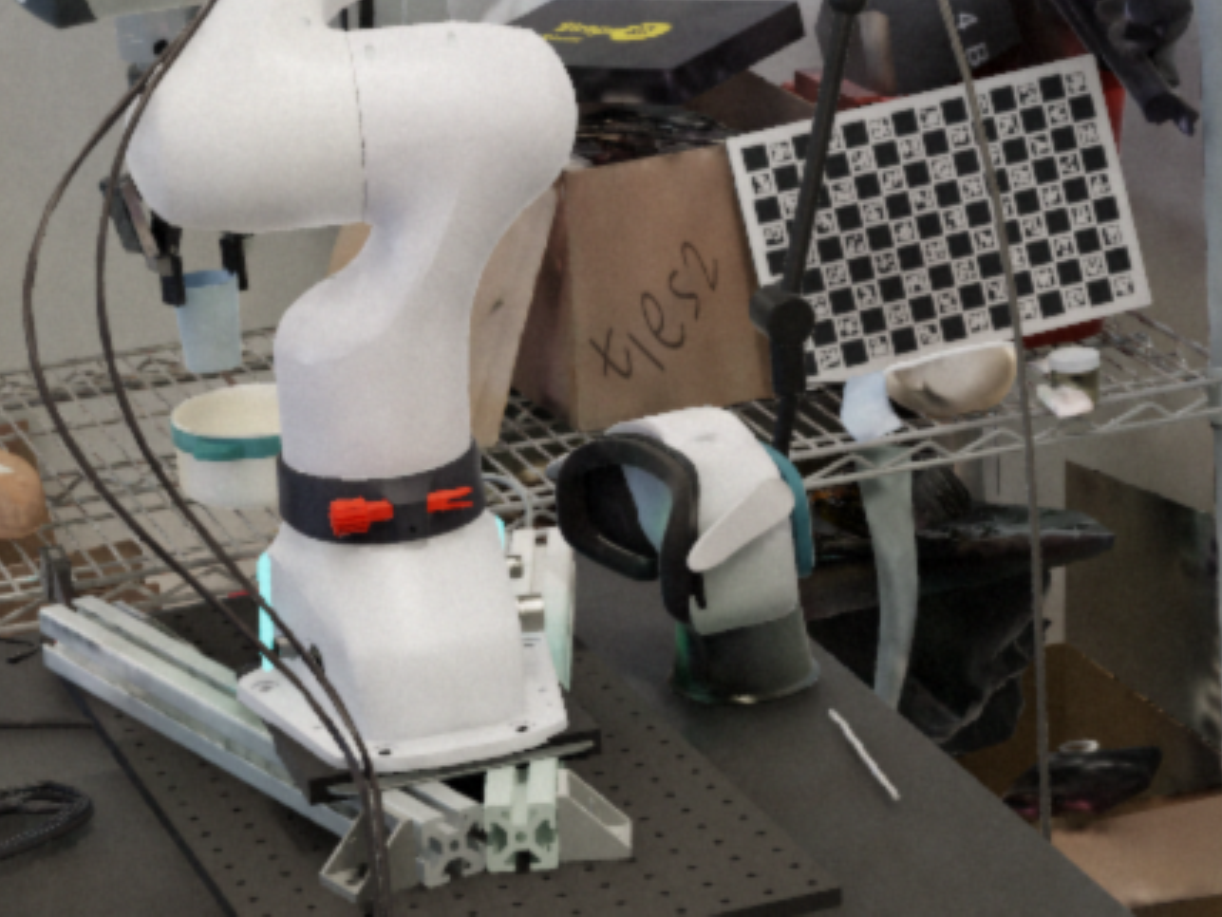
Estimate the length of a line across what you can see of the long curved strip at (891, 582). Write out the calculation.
Physical size ≈ 16.8 cm
Endpoints: (884, 476), (900, 696)
Apparent size = √((900 - 884)² + (696 - 476)²) = 221 px
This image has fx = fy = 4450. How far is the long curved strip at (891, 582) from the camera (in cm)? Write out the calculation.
Depth = focal length × physical size / apparent size = 4450 × 16.8 / 221 = 338.3 cm
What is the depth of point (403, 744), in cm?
249.8
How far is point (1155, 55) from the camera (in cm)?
339.7
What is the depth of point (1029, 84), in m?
3.401
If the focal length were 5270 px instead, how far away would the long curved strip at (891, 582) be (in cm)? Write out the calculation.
Depth = focal length × physical size / apparent size = 5270 × 16.8 / 221 = 400.6 cm
